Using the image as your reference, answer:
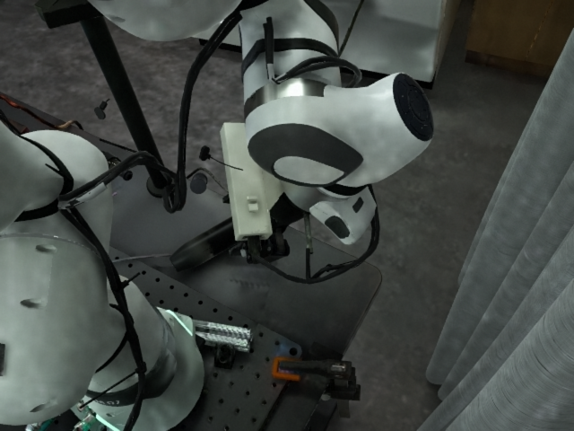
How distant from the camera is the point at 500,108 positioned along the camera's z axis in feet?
6.622

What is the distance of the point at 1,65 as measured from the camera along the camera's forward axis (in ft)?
7.774

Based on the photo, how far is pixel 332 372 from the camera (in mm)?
795

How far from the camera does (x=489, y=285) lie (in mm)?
1046

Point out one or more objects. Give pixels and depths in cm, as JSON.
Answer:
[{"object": "black cylinder", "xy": [180, 258], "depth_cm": 91.1}]

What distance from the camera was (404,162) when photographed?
0.616 meters

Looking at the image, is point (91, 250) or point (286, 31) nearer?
point (91, 250)

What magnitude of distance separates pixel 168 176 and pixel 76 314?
0.153 metres

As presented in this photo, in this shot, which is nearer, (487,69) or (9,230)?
(9,230)

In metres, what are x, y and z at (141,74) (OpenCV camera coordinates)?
(-0.524, -0.504, 2.265)

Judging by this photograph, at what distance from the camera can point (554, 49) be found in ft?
6.165

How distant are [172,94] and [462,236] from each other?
3.594 ft

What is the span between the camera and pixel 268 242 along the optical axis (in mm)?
761

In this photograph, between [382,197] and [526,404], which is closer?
[526,404]

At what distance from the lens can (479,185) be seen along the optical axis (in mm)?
1882

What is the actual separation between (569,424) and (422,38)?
1.480m

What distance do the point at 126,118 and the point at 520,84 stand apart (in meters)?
1.580

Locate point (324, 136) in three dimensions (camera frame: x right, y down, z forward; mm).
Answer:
(33, -71, 561)
